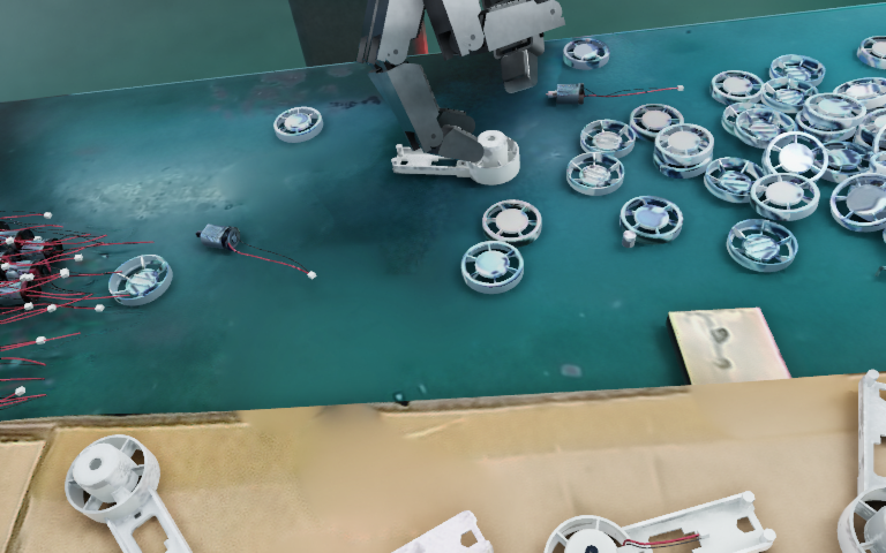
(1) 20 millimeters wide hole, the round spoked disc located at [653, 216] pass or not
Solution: no
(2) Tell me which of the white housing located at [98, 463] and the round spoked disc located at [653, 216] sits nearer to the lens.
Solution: white housing
